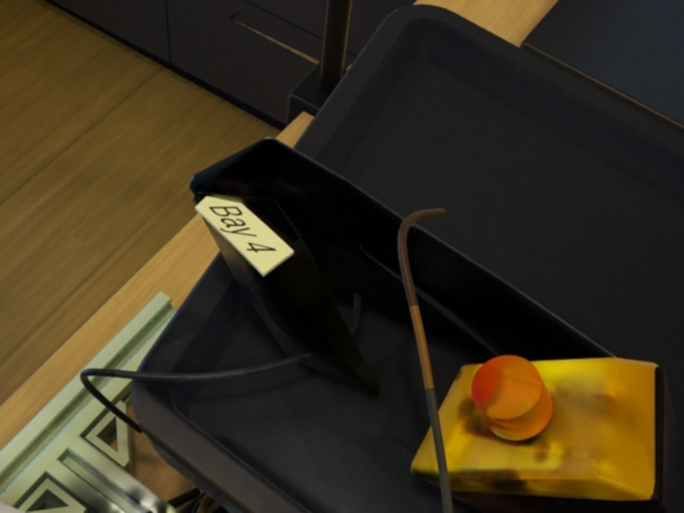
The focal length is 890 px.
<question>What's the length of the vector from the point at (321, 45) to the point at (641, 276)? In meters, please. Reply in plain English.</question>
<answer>My estimate is 1.27 m.</answer>
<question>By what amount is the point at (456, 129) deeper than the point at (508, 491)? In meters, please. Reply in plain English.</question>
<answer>The gap is 0.21 m.</answer>
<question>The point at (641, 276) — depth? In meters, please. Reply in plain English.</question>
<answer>0.62 m.</answer>
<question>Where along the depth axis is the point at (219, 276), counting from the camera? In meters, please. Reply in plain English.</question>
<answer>Approximately 0.55 m.</answer>
